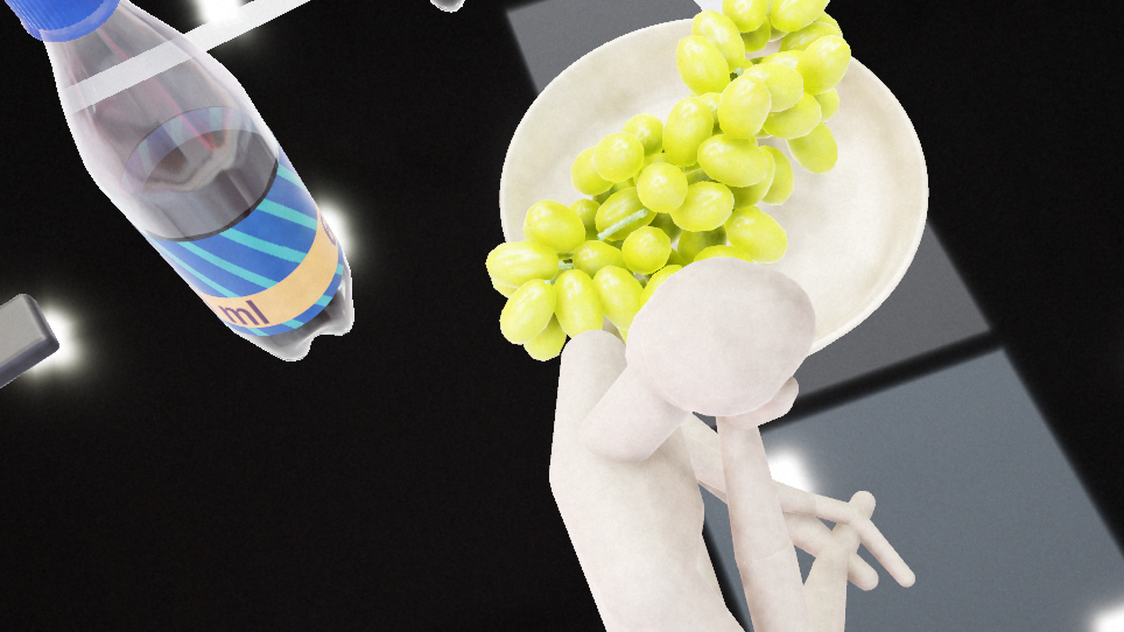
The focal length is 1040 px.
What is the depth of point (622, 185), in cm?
47.0
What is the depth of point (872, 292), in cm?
46.2
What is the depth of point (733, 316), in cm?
23.7
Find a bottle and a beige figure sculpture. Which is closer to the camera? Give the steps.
Bottle: pixel (280, 290), depth ~ 43.8 cm
Beige figure sculpture: pixel (631, 508), depth ~ 27.1 cm
Comparison: 27.1 < 43.8
Closer to the camera: beige figure sculpture
